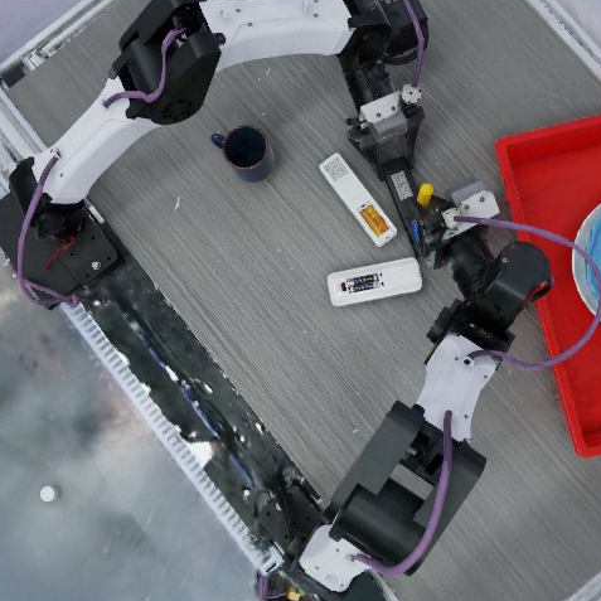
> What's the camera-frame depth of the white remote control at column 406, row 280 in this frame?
94.5 centimeters.
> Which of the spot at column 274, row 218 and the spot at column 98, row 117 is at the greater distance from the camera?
The spot at column 274, row 218.
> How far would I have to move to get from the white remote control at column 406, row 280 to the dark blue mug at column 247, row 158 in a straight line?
30.1 centimeters.
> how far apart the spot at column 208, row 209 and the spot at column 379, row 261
26.8 centimeters.
